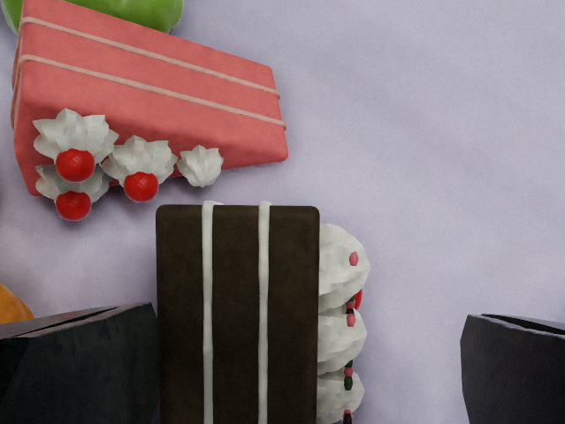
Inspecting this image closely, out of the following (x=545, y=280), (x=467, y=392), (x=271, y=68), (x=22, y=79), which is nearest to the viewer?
(x=467, y=392)

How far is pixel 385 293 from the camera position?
15.8cm

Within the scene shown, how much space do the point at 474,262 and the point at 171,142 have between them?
3.23 inches

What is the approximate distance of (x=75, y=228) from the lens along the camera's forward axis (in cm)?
16.6

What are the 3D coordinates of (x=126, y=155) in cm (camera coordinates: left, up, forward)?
(3.7, 1.4, 15.3)

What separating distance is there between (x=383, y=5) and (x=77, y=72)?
0.337ft

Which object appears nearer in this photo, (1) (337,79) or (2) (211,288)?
(2) (211,288)

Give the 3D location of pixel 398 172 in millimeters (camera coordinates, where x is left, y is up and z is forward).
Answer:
(-32, 11, 173)

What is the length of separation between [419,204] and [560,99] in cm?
5.7

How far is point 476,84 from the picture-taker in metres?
0.187

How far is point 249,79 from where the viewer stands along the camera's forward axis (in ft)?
0.580

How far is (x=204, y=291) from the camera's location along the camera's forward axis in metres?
0.122

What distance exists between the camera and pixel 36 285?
0.159 m

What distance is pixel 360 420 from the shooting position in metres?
0.145

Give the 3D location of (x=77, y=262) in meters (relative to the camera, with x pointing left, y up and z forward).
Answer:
(0.052, -0.013, 0.162)

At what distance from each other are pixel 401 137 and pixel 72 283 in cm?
9.6

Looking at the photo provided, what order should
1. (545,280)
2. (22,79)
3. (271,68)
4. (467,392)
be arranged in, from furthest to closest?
1. (271,68)
2. (545,280)
3. (22,79)
4. (467,392)

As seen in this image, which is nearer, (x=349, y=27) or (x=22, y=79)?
(x=22, y=79)

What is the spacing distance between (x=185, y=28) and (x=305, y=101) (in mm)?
46

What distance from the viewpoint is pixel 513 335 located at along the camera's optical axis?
0.089 metres

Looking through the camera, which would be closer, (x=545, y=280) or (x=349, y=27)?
(x=545, y=280)

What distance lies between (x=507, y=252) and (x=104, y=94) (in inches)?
4.21

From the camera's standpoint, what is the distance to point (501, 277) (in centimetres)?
16.0
